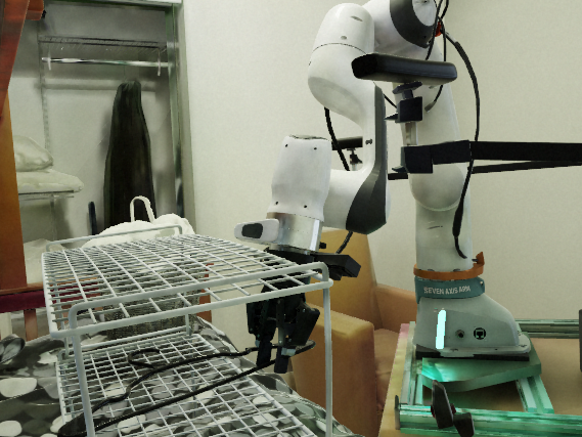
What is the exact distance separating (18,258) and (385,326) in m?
1.671

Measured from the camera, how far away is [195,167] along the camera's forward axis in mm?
2659

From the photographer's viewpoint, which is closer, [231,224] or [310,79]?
[310,79]

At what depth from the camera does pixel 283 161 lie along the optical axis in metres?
0.850

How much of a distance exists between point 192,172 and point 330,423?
7.183ft

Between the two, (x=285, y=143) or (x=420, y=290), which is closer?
(x=285, y=143)

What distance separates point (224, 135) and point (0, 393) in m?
1.752

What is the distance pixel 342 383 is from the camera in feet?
7.330

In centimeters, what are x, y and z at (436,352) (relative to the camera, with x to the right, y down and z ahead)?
(28.2, 26.1, 113.6)

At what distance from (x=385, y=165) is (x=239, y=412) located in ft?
1.663

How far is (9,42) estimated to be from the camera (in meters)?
0.721

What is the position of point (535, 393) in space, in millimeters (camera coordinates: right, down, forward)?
(429, 307, 1037)

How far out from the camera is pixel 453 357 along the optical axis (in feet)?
3.703

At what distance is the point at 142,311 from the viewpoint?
1261mm

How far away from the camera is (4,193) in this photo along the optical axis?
156.7cm

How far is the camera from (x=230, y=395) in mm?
1139

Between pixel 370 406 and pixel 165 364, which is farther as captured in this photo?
pixel 370 406
